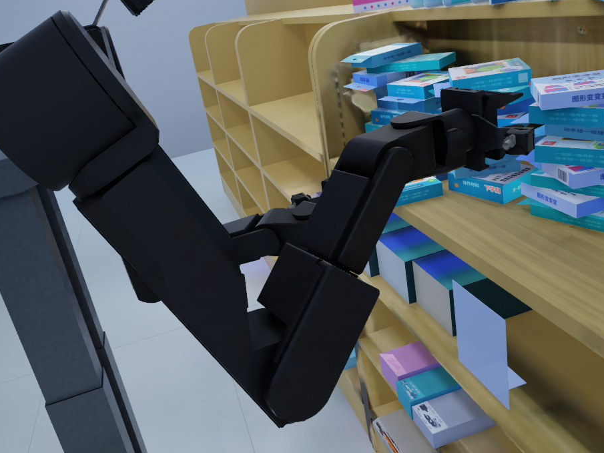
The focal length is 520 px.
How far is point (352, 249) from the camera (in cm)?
56.9
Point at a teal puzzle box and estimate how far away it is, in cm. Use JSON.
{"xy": [559, 149], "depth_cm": 73.5}
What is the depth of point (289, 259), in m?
0.589
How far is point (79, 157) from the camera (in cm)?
43.0
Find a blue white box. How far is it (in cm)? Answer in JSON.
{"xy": [570, 87], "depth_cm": 71.2}
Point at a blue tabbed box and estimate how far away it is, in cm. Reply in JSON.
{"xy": [414, 49], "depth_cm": 113.0}
